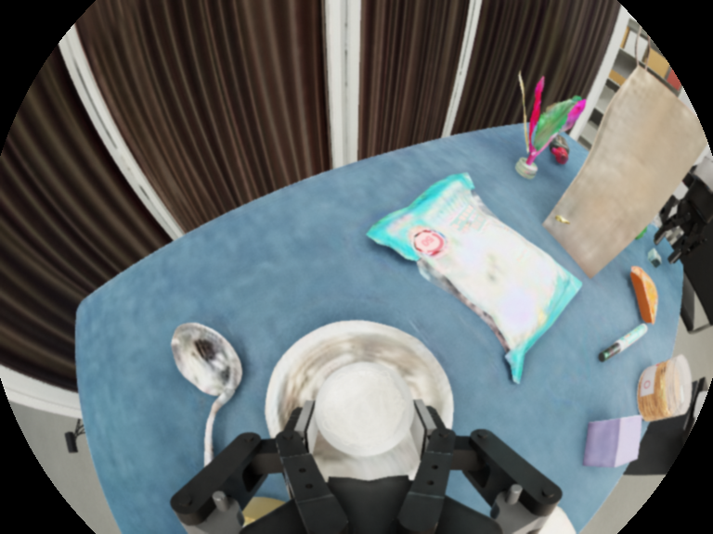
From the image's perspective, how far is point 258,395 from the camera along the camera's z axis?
198 millimetres

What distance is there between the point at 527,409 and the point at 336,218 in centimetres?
29.7

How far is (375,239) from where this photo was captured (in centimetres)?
25.5

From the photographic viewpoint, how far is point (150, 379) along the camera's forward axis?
0.194m

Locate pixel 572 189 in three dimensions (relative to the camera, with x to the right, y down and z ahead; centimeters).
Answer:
(27.0, -9.7, 23.2)

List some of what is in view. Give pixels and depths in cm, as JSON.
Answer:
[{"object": "brown paper bag", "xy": [632, 177], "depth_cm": 15.1}, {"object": "purple box", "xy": [596, 427], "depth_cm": 14.7}, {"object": "silver ladle", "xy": [208, 361], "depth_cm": 20.5}, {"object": "orange packet", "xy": [641, 283], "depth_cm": 22.2}]

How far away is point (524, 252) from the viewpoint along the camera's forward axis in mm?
233

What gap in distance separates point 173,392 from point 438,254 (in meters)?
0.307

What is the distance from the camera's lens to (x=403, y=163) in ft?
1.172

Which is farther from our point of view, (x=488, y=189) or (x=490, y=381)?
(x=488, y=189)

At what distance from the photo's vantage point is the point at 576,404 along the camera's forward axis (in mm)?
178

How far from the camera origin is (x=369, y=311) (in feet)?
0.791

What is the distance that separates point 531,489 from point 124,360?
0.367 metres

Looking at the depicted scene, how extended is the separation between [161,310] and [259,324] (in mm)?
133

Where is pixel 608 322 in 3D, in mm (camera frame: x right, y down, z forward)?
(340, 75, 222)

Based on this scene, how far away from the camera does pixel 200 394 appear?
193 millimetres

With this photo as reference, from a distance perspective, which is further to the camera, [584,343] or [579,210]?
[579,210]

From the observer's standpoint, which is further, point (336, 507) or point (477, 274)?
point (477, 274)
